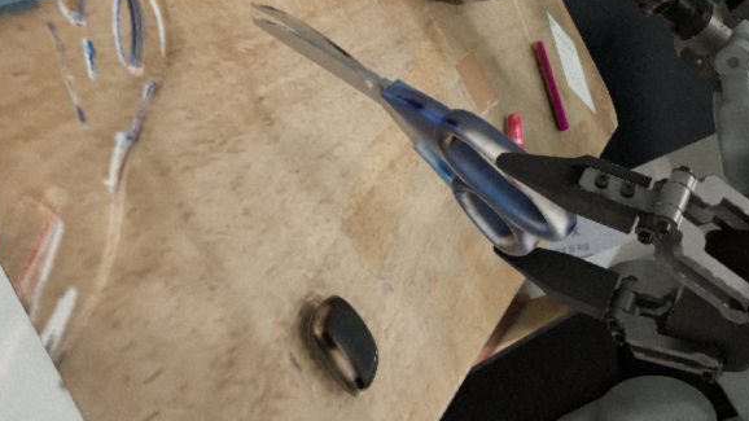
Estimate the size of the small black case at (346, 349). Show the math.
Real size: about 5.2 cm
Edges: (317, 305), (370, 384)
Size in pixels = sqrt((370 - 317)^2 + (384 - 305)^2) = 95 px
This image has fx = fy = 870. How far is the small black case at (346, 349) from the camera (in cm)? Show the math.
Distance = focal length * real size / size in pixels = 870 * 5.2 / 95 = 47.6 cm
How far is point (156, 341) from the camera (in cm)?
38.3
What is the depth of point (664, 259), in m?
0.321
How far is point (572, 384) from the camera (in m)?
1.112
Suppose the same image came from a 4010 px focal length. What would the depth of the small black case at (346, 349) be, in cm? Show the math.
Distance = focal length * real size / size in pixels = 4010 * 5.2 / 95 = 219.5 cm
